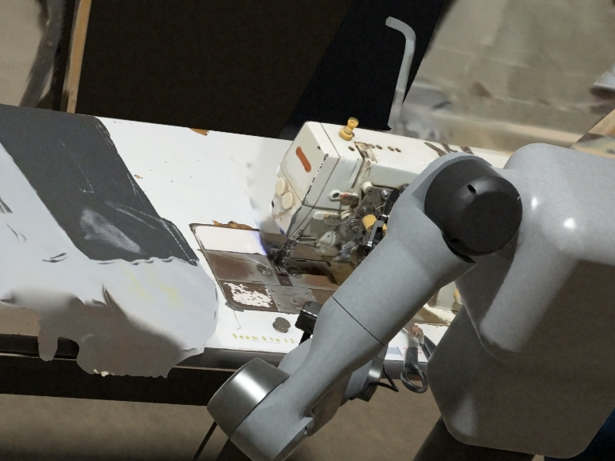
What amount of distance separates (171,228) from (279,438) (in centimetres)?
76.5

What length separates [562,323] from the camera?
2852 millimetres

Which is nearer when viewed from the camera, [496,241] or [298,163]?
[496,241]

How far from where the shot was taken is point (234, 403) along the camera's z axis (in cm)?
280.6

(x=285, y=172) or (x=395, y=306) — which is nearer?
(x=395, y=306)

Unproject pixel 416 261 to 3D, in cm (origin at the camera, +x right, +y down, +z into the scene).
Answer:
(12.6, 3.6, 279.3)

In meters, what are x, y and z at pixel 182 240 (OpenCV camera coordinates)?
(-0.181, 0.015, 3.491)

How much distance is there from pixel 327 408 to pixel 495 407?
21.1cm

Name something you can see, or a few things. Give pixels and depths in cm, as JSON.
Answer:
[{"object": "dark grey scissors", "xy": [425, 346], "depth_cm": 353.5}]

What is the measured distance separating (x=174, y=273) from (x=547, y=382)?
0.667m

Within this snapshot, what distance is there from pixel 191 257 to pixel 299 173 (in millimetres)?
202

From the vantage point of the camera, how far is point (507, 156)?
3606 millimetres

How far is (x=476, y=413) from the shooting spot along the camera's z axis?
297.1 cm

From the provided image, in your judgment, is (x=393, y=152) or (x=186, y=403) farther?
(x=186, y=403)

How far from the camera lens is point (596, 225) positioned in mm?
2794

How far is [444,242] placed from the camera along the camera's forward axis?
9.138ft

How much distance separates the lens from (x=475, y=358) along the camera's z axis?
9.726ft

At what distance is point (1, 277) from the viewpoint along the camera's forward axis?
3229 millimetres
